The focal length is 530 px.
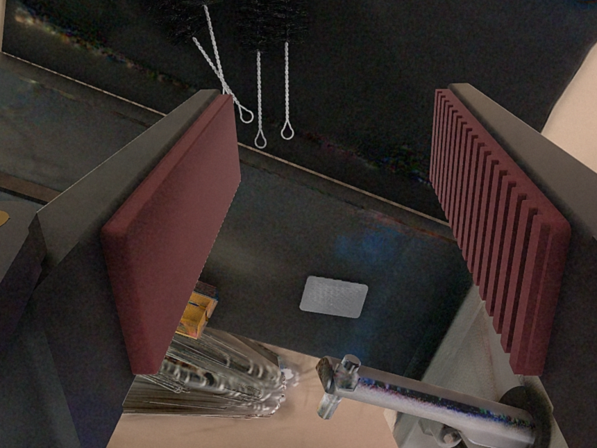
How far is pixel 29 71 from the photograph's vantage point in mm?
273

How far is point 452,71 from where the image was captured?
32.5 cm

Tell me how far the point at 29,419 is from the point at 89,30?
0.922 ft

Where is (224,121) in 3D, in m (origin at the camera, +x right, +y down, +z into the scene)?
(-0.016, -0.022, 0.113)

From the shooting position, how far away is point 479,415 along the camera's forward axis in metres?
0.222

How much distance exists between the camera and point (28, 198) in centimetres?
27.9

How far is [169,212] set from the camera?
0.075 meters

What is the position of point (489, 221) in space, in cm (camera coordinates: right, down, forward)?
(2.8, 0.0, 7.6)

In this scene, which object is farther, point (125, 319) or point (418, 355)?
point (418, 355)

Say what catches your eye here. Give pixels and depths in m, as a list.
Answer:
- flat grey metal plate [326,299]: 0.318 m
- spindle [501,429]: 0.224 m
- small bottle brush [189,31]: 0.287 m

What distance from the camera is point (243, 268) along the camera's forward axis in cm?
30.6

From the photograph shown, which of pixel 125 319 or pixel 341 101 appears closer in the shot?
pixel 125 319

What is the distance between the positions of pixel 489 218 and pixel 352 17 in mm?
258

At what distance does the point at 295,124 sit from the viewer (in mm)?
323

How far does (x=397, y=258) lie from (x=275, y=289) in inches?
2.97

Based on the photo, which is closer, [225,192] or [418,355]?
[225,192]

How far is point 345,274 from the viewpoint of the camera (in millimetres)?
317
